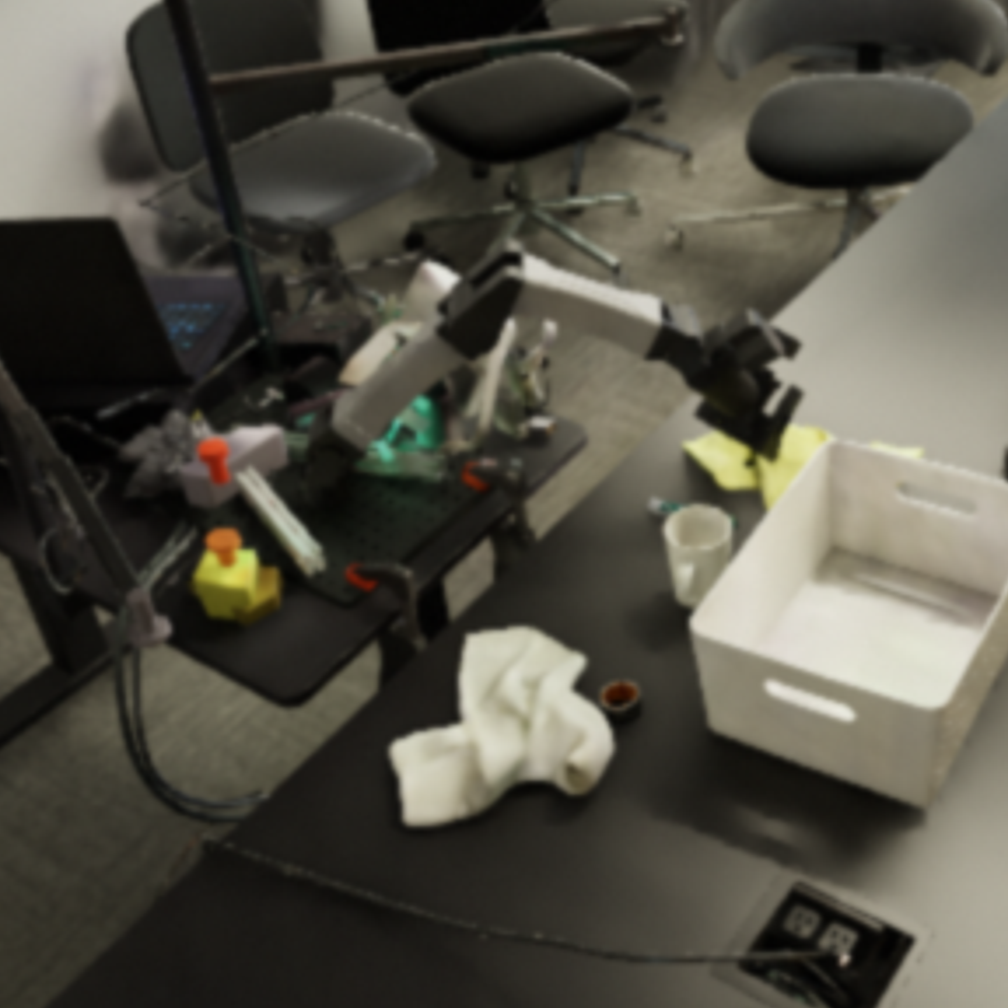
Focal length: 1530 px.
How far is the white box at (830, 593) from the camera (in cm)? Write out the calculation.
True size ≈ 31.8 cm
Opposite edges: (735, 558), (1003, 658)
Apparent size = sqrt((1003 - 735)^2 + (658 - 558)^2) = 286 px
Distance from the camera = focal length * true size / apparent size = 1530 * 31.8 / 286 = 170.1 cm
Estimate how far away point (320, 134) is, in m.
3.653
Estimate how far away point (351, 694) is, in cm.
283.7
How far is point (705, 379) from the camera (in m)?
1.907
